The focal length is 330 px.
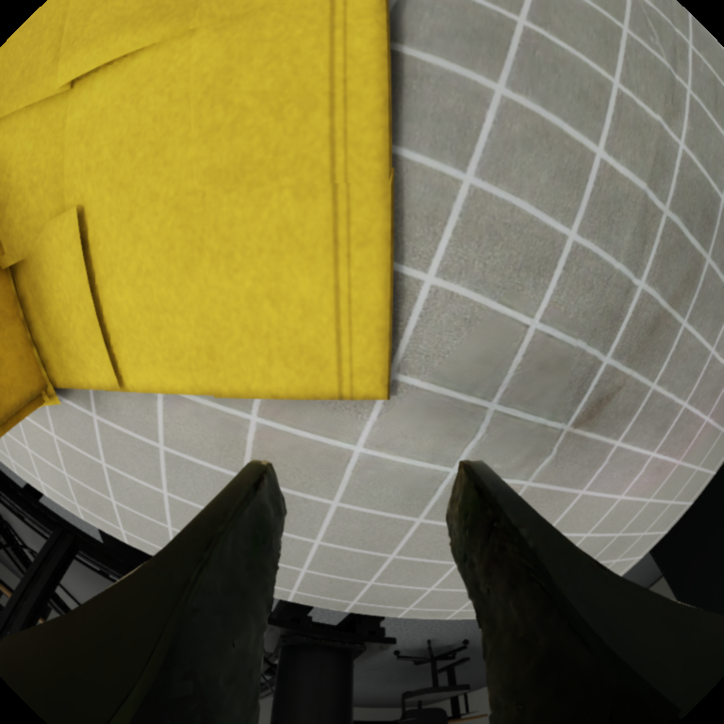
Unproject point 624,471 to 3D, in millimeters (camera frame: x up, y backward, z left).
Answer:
(-70, -155, -167)

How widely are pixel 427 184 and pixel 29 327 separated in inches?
8.06

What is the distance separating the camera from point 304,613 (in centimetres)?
23.5

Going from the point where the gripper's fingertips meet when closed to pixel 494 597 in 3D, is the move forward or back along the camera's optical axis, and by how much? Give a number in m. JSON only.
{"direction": "back", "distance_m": 0.029}

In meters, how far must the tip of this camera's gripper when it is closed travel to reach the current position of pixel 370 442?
0.063

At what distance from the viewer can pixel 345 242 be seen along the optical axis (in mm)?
102

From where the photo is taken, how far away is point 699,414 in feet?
0.456

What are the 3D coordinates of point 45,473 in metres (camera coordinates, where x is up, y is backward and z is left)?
(-0.090, -0.169, 0.256)

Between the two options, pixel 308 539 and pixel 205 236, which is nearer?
pixel 205 236

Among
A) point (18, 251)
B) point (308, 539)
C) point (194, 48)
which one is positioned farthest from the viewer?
point (308, 539)

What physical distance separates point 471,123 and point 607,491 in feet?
0.717

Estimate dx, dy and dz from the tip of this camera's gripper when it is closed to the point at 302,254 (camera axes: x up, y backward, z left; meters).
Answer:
(0.065, -0.026, 0.022)

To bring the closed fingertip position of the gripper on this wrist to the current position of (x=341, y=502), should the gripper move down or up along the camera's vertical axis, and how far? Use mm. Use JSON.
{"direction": "down", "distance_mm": 42}

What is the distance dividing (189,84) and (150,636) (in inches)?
5.69

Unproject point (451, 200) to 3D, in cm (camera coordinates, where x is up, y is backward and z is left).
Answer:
(5.5, -10.0, -3.0)

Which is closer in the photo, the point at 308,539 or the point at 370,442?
the point at 370,442

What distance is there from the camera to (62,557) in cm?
21.6

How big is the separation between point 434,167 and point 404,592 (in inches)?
10.16

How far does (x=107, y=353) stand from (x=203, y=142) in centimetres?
9.9

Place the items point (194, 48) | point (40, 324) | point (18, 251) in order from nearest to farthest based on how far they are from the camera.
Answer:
point (194, 48) → point (18, 251) → point (40, 324)

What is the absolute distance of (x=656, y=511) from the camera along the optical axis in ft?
0.589

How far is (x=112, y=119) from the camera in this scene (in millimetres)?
77

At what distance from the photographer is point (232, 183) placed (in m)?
0.093

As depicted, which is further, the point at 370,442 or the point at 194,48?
the point at 370,442

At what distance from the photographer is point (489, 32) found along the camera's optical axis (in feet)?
0.232

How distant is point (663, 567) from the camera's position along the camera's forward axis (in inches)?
29.99

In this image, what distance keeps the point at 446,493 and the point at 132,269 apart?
175 millimetres
